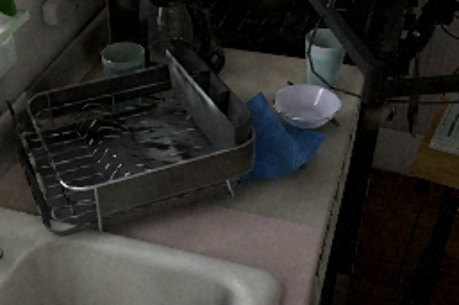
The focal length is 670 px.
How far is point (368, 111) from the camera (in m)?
1.65
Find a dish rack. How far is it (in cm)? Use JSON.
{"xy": [172, 172], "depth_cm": 111.1}
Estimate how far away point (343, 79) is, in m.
1.52
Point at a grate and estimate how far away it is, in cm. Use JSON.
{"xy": [397, 13], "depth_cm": 168.9}
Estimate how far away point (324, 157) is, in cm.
129.6
